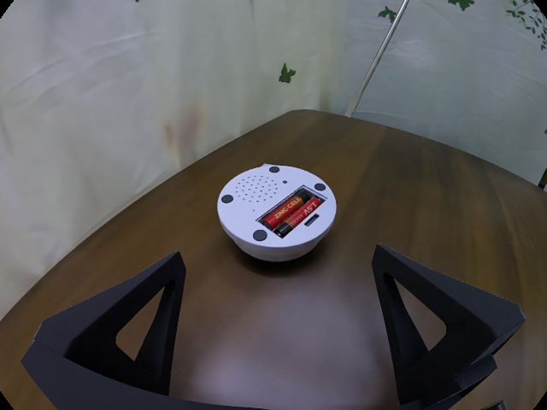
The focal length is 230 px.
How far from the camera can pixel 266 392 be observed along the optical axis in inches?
3.91

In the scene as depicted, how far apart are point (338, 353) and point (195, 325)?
0.096 m

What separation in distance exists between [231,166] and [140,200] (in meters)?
0.125

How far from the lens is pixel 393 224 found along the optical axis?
200 millimetres

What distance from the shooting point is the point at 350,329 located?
0.128 meters

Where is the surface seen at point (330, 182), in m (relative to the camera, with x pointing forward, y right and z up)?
(0.258, 0.066, 0.026)

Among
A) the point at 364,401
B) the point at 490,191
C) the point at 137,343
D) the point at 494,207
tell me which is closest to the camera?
the point at 364,401

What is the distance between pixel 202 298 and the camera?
5.92 inches

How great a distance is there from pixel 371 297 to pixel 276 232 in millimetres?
84

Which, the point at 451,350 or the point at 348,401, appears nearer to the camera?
the point at 451,350

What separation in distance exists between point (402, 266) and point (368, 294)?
0.080 meters

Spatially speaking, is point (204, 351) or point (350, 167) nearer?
point (204, 351)

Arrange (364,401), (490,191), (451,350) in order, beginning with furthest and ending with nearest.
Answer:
(490,191)
(364,401)
(451,350)

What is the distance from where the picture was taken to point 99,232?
203mm

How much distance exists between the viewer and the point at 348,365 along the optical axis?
0.109 m

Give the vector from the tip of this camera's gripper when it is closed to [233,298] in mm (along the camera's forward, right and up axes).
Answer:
(41, -31, -39)

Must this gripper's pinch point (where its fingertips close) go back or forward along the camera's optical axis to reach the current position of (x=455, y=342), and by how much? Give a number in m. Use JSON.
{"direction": "back", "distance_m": 0.066}

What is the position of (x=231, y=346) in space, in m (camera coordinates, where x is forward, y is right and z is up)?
(0.123, -0.027, -0.089)

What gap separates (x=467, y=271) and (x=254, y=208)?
19.7cm

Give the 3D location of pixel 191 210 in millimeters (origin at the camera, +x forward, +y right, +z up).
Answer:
(228, -86, -6)

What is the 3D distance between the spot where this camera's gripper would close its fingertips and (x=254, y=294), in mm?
59

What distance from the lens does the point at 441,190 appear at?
0.239 meters

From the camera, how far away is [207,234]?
0.658ft

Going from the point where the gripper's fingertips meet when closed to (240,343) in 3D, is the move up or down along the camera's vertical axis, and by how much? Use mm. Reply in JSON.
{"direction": "down", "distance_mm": 61}

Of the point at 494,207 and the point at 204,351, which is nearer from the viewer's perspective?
the point at 204,351

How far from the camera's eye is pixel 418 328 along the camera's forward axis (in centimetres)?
12.0

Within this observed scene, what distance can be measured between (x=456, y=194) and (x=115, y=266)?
1.307ft
